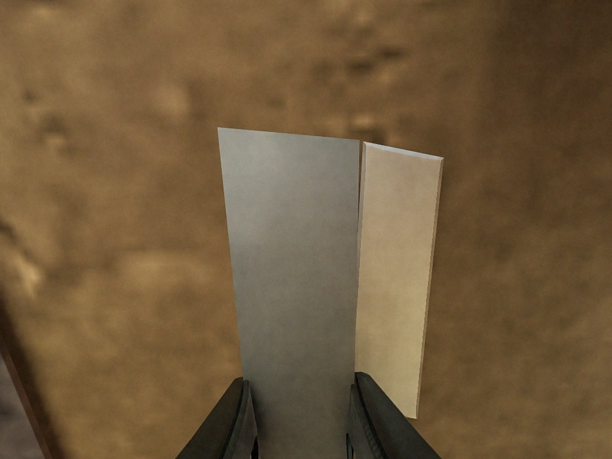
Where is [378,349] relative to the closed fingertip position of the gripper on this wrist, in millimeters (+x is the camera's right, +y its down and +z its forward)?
(29, 8, 65)

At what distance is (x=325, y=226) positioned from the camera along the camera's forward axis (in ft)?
0.247

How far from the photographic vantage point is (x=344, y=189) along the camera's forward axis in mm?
73

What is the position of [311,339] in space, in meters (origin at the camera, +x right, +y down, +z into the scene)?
(0.001, 0.022, 0.084)

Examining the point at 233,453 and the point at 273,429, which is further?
the point at 273,429

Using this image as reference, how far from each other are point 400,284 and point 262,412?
0.072 metres

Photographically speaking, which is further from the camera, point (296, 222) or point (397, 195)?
point (397, 195)

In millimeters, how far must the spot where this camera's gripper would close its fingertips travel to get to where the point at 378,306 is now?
64

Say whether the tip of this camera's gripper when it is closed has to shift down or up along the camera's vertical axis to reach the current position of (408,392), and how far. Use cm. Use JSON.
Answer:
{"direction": "down", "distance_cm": 2.8}

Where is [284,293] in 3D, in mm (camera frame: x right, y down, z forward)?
(-4, 13, 81)

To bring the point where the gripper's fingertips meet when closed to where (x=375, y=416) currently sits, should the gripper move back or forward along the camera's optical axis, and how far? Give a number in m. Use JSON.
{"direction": "back", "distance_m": 0.020}

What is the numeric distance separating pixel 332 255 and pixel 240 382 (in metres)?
0.036

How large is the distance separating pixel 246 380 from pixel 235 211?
0.125 ft

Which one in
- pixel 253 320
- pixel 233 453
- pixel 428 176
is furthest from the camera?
pixel 428 176

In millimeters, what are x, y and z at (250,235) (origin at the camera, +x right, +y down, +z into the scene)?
(-10, 1, 78)

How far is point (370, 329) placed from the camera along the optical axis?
0.155m

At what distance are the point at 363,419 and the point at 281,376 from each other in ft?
0.073

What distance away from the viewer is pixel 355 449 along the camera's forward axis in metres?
0.076

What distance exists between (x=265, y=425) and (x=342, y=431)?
0.67 inches

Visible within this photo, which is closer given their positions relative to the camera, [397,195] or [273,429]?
[273,429]

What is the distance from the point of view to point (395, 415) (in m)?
0.074

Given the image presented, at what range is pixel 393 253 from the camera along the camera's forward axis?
0.465 ft

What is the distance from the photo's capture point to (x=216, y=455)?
0.063 m

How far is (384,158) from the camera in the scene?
0.127m

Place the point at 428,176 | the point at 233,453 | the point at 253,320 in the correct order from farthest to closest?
the point at 428,176
the point at 253,320
the point at 233,453

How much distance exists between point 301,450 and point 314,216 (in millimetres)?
57

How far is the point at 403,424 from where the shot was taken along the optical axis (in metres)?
0.070
